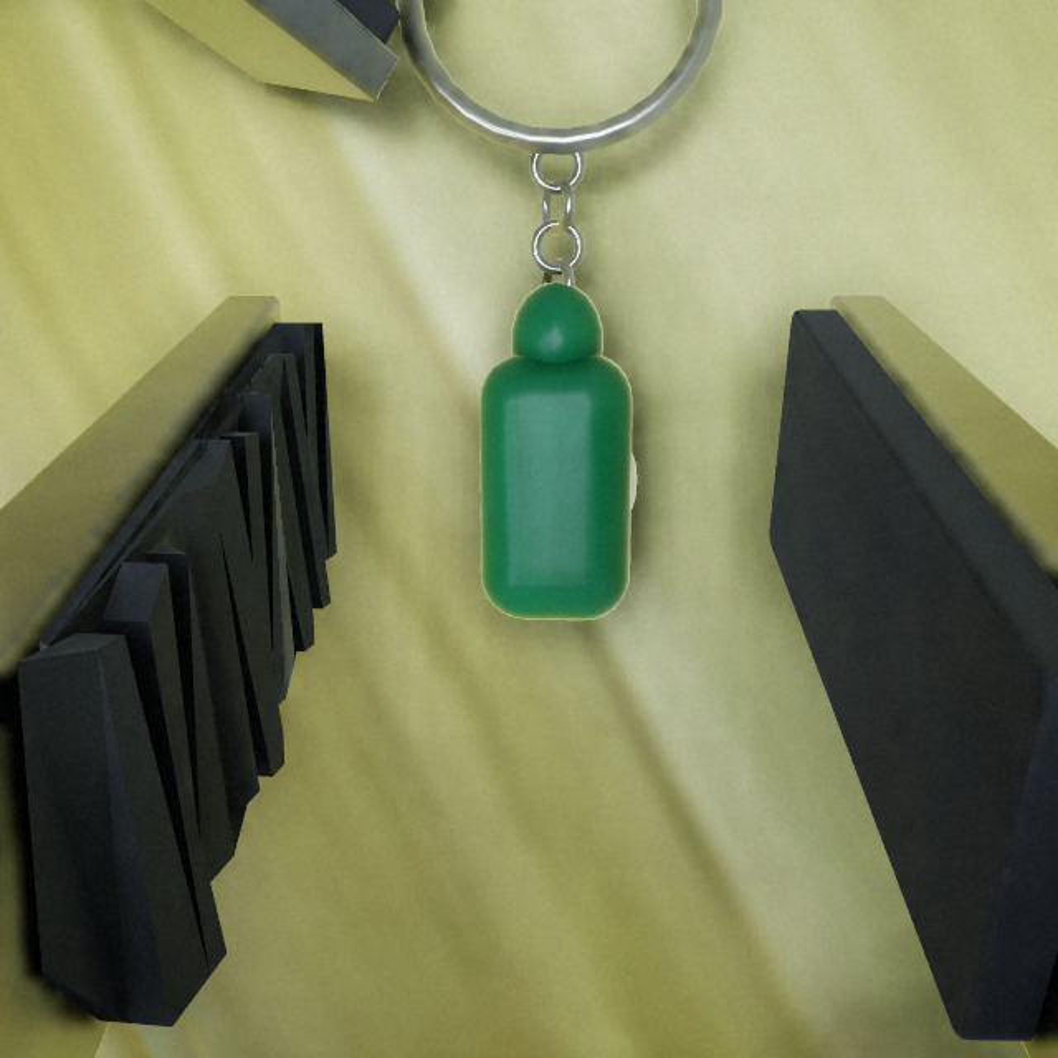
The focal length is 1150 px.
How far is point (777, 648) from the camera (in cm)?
10.7
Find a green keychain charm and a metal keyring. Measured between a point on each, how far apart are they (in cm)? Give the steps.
Green keychain charm: pixel (534, 528), depth ≈ 9.5 cm
Metal keyring: pixel (467, 118), depth ≈ 9.4 cm
Gap across the image ≈ 3.4 cm
Depth gap = 9.5 − 9.4 = 0.1 cm
Total distance = √(gap across the image² + depth gap²) = √(3.4² + 0.1²) = 3.4 cm
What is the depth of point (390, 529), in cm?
10.7
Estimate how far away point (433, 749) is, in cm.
10.7
